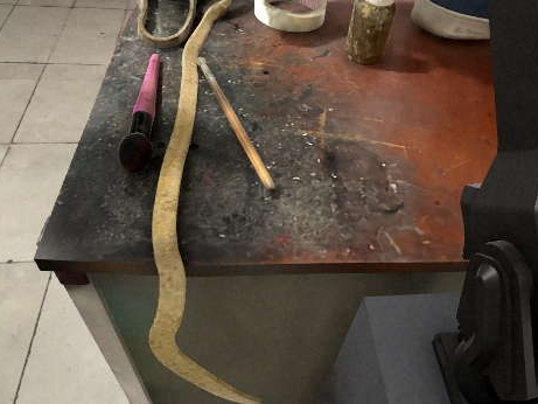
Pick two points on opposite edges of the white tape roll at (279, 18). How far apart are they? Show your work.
True span ≈ 9.1 cm
Opposite edges: (254, 3), (325, 13)
Span in the image = √((325 − 254)² + (13 − 3)²) = 72 px
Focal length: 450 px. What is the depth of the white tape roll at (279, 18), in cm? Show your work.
Depth = focal length × true span / span in the image = 450 × 9.1 / 72 = 56.9 cm
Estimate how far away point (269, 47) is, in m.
0.54
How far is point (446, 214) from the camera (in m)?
0.40
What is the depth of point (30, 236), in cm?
159.8
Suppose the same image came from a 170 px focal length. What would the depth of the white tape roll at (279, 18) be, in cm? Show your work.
Depth = focal length × true span / span in the image = 170 × 9.1 / 72 = 21.5 cm
